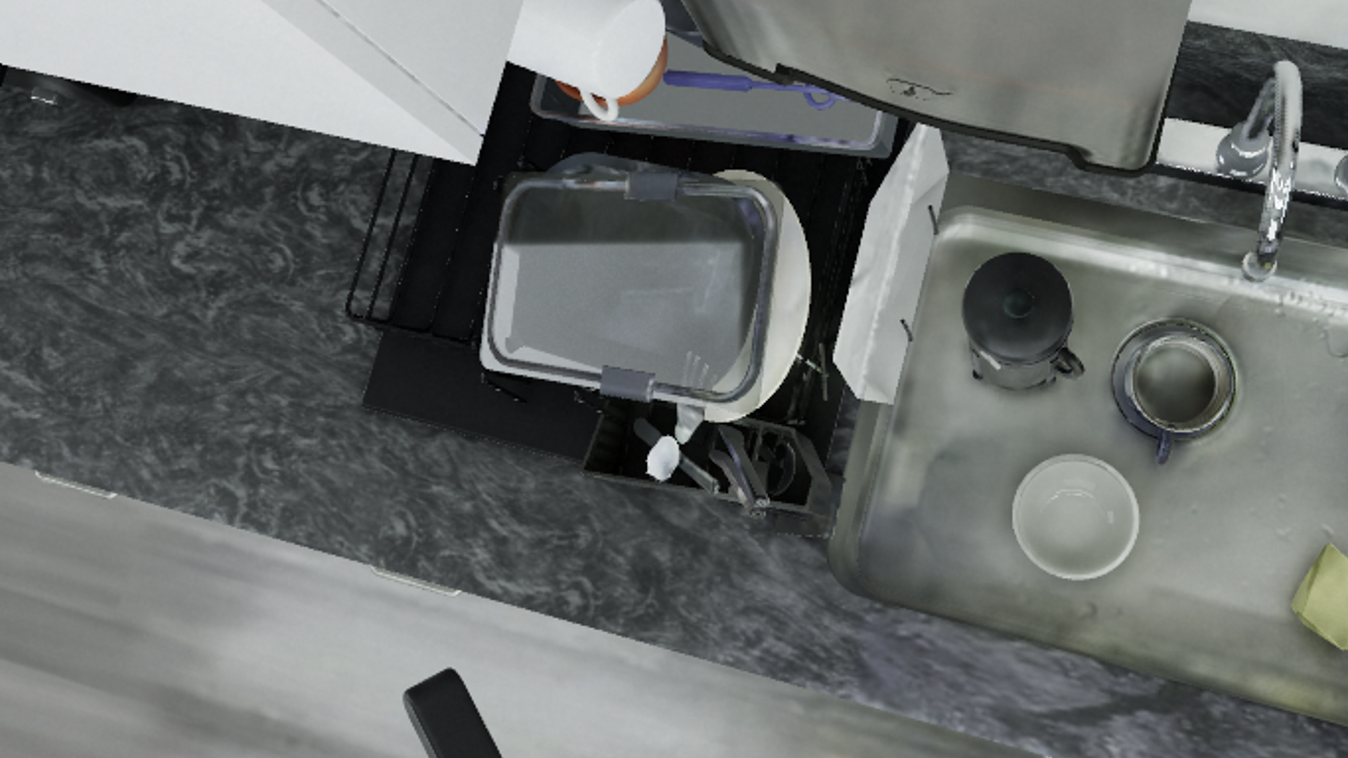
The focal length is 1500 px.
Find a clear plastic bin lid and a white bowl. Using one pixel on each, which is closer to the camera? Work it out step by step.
Clear plastic bin lid: pixel (622, 297), depth ≈ 119.0 cm
White bowl: pixel (1062, 504), depth ≈ 142.8 cm
Compare the depths: 119.0 < 142.8
Closer: clear plastic bin lid
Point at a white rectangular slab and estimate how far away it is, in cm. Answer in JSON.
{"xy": [897, 277], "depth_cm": 134.5}
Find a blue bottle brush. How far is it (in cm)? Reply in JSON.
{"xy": [733, 81], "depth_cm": 129.3}
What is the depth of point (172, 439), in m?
1.457
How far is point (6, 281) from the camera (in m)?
1.525
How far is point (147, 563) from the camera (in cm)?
229.5
